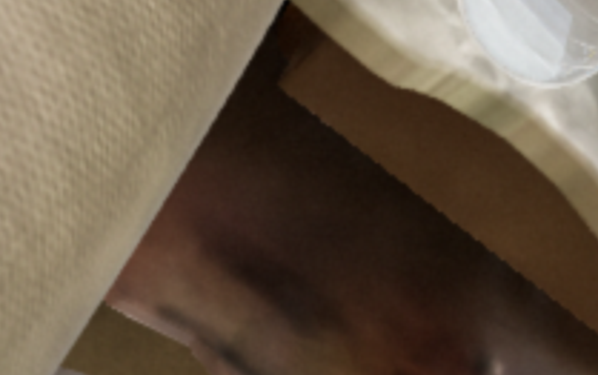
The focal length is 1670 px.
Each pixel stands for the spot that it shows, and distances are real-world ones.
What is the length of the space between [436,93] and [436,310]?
231 millimetres

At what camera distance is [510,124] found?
1.964 ft

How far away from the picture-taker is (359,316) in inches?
30.73

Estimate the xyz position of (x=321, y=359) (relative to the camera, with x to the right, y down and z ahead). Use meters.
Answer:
(0.010, 0.078, 0.760)

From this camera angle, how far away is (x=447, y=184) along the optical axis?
0.684m

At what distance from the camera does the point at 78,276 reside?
36.4 centimetres

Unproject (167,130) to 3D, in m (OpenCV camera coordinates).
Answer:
(-0.030, -0.013, 0.384)

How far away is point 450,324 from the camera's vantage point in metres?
0.806

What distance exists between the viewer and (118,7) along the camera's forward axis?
35.6 cm

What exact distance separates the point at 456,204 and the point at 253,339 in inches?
4.62

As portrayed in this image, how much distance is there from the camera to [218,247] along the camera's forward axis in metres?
0.756

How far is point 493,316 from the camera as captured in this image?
822 millimetres

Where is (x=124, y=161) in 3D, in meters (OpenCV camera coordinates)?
(-0.038, -0.006, 0.367)

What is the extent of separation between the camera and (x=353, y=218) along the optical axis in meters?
0.802
